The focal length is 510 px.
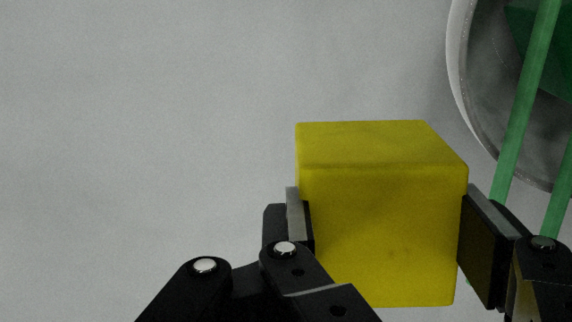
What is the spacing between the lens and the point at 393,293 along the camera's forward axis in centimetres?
16.2

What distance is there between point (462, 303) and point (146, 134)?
248 mm

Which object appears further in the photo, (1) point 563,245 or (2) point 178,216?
(2) point 178,216

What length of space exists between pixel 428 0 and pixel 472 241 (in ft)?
0.605

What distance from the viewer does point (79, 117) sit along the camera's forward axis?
0.305 meters

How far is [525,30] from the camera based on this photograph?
0.863ft

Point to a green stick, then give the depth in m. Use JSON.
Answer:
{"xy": [507, 171], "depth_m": 0.229}

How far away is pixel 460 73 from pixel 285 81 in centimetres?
11.1

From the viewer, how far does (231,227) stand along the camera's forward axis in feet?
1.105

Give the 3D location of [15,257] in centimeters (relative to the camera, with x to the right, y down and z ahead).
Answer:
(-17.9, 6.4, 33.9)

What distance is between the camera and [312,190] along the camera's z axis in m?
0.150

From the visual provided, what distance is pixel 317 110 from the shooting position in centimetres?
30.9

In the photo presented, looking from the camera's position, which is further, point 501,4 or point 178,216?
point 178,216

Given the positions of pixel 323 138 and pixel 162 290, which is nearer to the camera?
pixel 162 290

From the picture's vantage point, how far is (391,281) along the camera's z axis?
161 mm

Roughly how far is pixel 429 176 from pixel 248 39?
17.3 centimetres

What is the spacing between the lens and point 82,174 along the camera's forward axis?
12.56 inches

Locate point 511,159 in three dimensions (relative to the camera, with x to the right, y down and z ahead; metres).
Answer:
(0.100, -0.001, 0.227)
